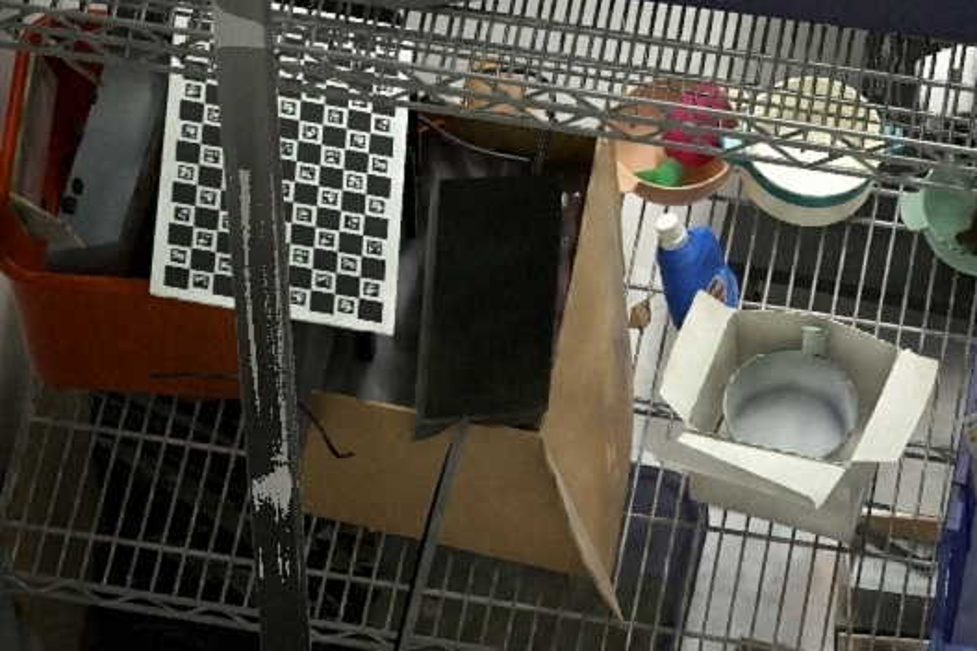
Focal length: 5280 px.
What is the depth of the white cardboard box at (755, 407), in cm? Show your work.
Actual span: about 20.5 cm
Edge pixels: (661, 381), (902, 449)
Span in the image = sqrt((902 - 661)^2 + (449 - 381)^2) = 250 px
Distance = focal length * actual span / span in the image = 5280 * 20.5 / 250 = 433.0 cm
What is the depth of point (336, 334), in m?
4.342
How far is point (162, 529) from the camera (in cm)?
475.0
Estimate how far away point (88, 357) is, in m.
4.418
